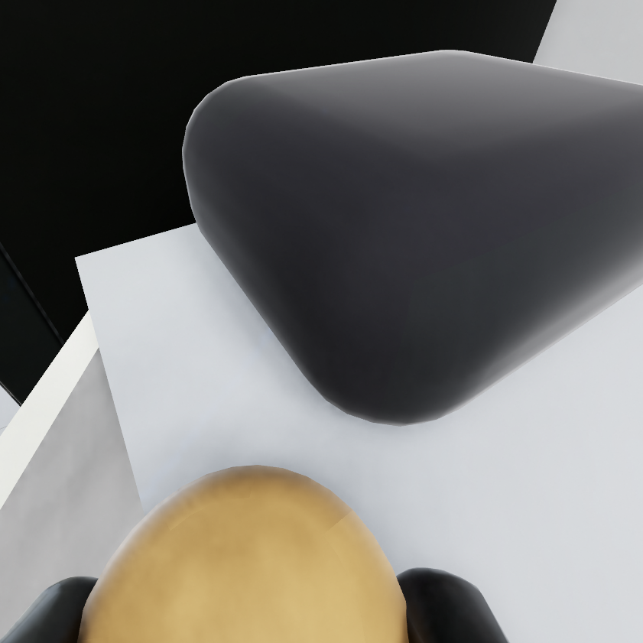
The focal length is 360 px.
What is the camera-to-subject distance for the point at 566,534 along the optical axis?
0.122 metres

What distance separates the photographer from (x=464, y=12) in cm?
31.4

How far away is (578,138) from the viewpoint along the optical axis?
0.334 feet

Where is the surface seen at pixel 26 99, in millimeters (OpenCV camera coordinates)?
(-174, -132, 178)

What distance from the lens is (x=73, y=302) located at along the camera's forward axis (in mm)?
280

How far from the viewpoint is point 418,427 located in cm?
14.0

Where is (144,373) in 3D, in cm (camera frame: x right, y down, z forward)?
(-7.4, 1.9, 14.4)

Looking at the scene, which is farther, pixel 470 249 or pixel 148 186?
pixel 148 186

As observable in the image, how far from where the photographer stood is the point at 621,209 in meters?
0.101

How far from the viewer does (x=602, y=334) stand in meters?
0.178

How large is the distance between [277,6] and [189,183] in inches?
7.01

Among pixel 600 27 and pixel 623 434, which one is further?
pixel 600 27

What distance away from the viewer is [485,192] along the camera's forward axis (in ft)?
0.269

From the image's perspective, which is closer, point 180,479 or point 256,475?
point 256,475

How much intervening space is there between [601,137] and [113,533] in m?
0.284

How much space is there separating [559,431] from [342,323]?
0.340ft

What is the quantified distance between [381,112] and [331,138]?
0.025 m
